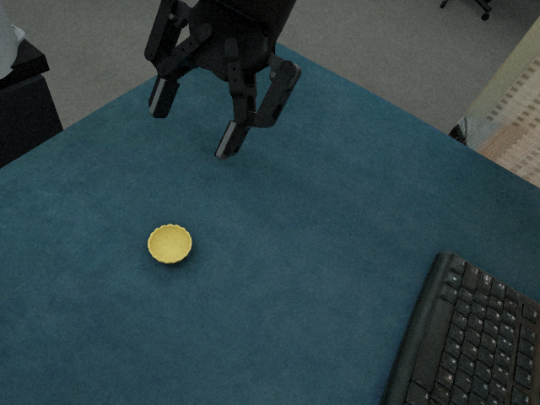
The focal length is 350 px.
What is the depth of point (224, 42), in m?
0.30
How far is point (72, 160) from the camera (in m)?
0.45
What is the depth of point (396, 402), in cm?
35.8
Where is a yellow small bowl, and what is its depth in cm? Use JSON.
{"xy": [164, 240], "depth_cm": 41.5}
